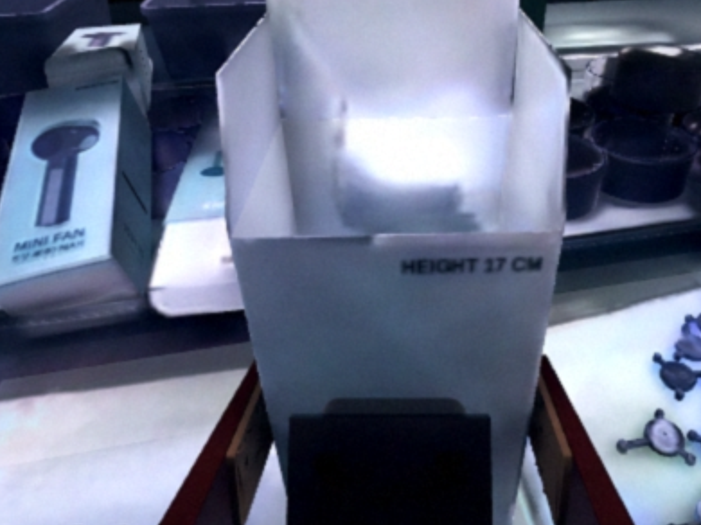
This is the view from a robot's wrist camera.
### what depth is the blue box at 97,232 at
33.6 cm

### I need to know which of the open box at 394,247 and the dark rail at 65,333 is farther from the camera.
the dark rail

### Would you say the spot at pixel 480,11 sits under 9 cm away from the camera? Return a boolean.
false

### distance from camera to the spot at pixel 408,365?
13.6 cm

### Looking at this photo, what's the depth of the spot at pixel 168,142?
52.3 cm

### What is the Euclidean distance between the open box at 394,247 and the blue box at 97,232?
27.2 cm

